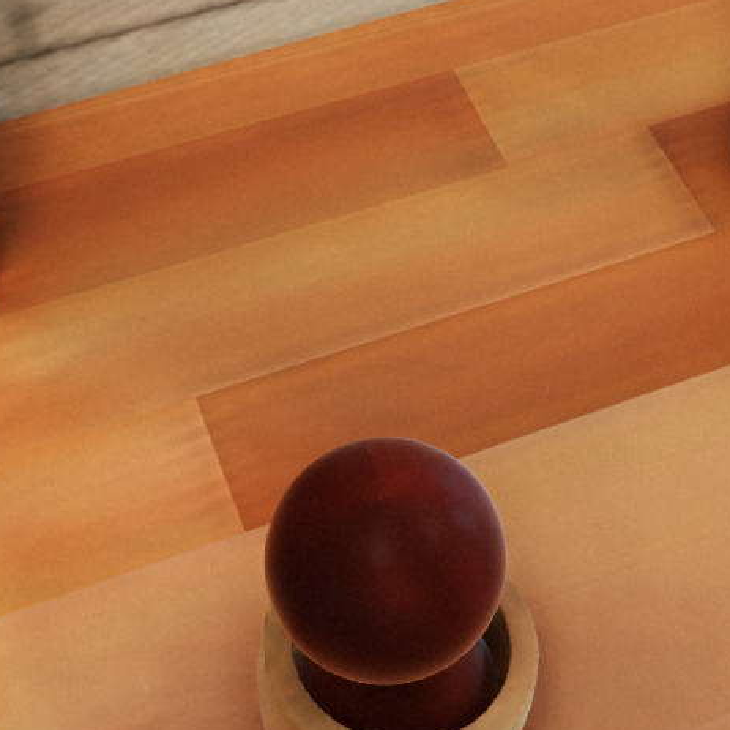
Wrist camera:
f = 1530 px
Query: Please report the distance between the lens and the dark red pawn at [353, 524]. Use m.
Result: The depth is 0.184 meters.
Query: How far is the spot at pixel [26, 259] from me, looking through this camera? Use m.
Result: About 0.298 meters.
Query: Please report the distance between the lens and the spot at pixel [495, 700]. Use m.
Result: I'd say 0.219 meters.
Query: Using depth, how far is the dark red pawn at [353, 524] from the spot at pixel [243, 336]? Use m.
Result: Around 0.108 meters.
